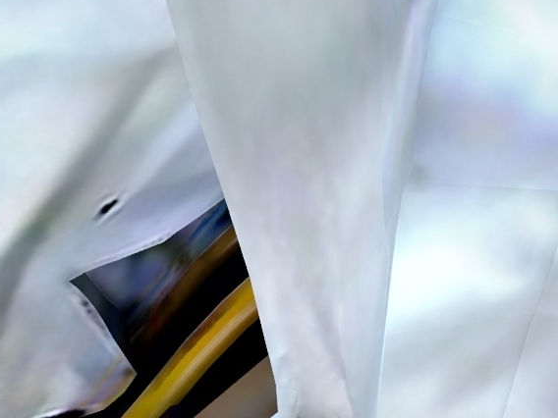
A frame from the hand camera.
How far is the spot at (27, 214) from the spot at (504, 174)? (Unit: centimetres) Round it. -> Approx. 32 cm
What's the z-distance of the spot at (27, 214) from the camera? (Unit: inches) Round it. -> Approx. 22 in
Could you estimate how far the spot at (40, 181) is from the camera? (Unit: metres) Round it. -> Approx. 0.53 m
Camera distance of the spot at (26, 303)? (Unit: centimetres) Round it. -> Approx. 61 cm
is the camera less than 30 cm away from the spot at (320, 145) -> Yes
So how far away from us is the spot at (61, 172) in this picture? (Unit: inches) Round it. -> Approx. 21 in
